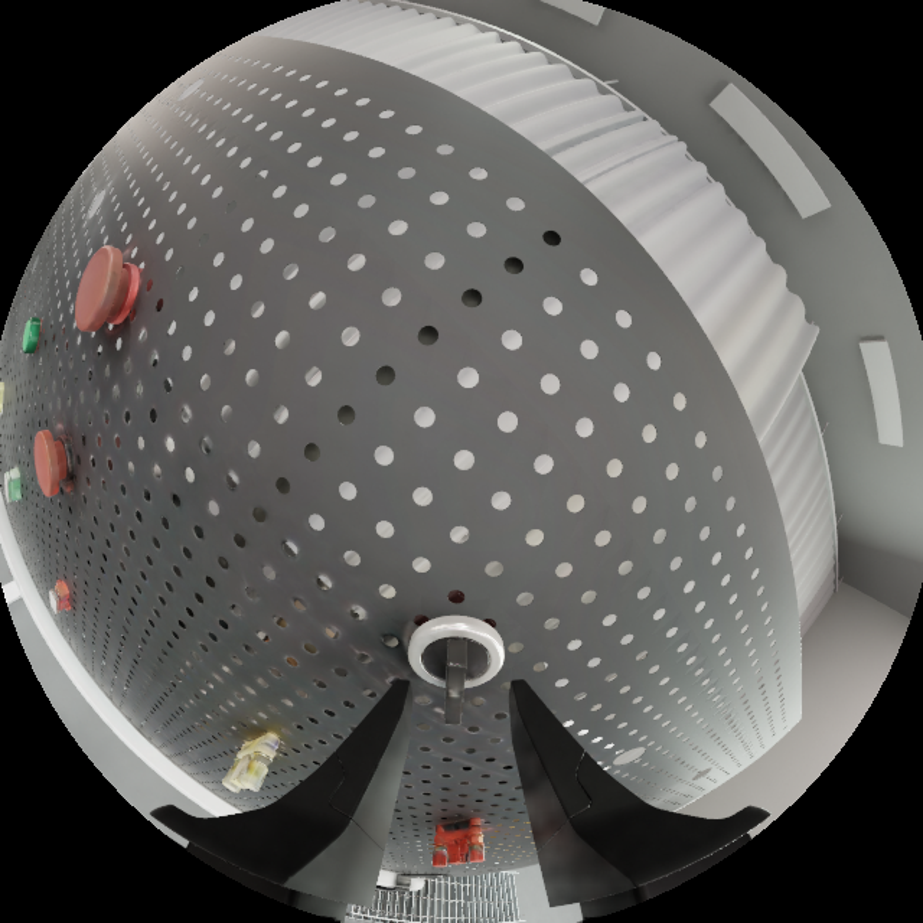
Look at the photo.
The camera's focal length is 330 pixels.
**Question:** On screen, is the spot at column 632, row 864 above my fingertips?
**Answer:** No.

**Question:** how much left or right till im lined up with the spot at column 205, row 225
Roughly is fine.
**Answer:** Should be 10 cm to the left.

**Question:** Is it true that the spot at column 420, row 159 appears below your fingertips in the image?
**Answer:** No.

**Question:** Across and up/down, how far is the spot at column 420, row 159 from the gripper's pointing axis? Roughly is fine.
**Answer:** The gripper should go 1 cm to the left and 17 cm up.

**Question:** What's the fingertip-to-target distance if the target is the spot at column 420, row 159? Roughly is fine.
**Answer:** Distance is 17 cm.

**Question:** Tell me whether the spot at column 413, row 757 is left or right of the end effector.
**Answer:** The answer is left.

